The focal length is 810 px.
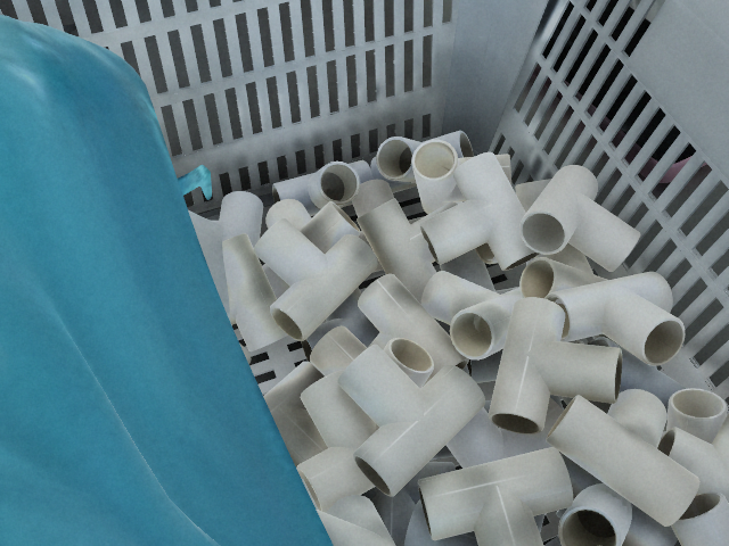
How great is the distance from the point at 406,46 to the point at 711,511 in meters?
0.29

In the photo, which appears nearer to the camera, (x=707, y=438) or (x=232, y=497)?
(x=232, y=497)

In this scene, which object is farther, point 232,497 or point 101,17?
point 101,17

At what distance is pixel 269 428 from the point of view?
6.31 inches

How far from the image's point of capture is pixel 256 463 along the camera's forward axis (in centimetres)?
15.3

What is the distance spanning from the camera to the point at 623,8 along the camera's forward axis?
0.29 metres

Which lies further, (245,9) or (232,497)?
(245,9)

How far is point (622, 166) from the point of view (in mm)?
303

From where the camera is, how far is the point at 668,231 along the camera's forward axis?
0.29 meters

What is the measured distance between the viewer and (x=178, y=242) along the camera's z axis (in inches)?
6.73

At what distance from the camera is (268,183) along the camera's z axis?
36.4 centimetres

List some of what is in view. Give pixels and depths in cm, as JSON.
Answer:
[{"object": "white fitting", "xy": [496, 487], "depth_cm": 23.4}, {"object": "white basket", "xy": [678, 76], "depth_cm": 27.4}]

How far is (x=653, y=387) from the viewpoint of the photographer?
27.6 cm

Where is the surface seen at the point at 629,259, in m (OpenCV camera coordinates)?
(0.118, -0.006, 0.361)

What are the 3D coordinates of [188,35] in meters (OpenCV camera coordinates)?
(-0.067, -0.090, 0.306)

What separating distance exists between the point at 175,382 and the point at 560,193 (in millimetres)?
187

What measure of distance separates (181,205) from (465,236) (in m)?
0.15

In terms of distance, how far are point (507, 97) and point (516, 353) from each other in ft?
0.46
